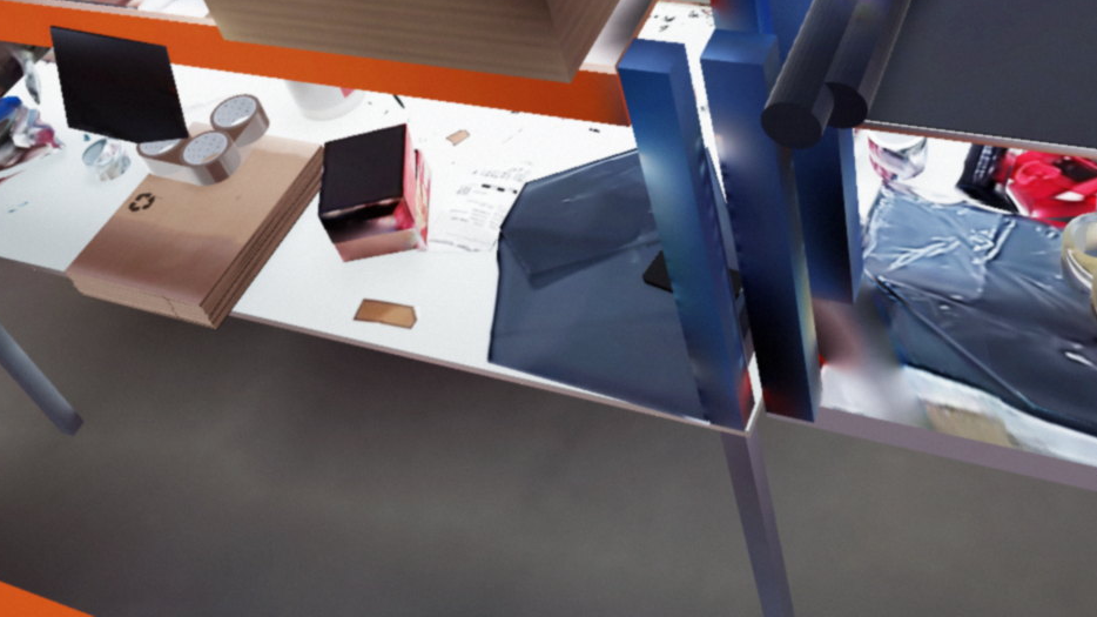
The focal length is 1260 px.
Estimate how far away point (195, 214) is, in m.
2.269
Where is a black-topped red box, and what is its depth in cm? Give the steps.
Location: (384, 176)
Opposite edges: (319, 193), (415, 174)
Apparent size = sqrt((415 - 319)**2 + (193 - 174)**2) = 98 px
Physical size ~ 17.1 cm
Depth = focal length * physical size / apparent size = 1260 * 17.1 / 98 = 219.9 cm
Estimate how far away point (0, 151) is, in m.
2.534
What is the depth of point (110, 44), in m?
1.691
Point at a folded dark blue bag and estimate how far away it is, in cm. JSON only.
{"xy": [586, 210], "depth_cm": 215.8}
